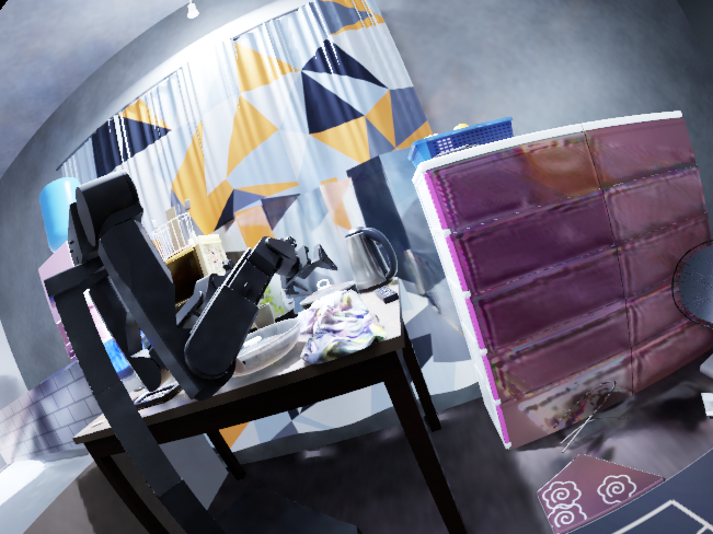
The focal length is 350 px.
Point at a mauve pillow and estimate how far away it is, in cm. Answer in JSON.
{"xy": [588, 492], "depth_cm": 84.5}
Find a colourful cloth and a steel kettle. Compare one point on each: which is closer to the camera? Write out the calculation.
Colourful cloth: at (352, 326), depth ≈ 76.7 cm
Steel kettle: at (375, 269), depth ≈ 125.9 cm
Depths: 76.7 < 125.9
Answer: colourful cloth
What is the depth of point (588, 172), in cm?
99.3
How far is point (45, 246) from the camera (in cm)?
139.3
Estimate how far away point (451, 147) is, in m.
1.05
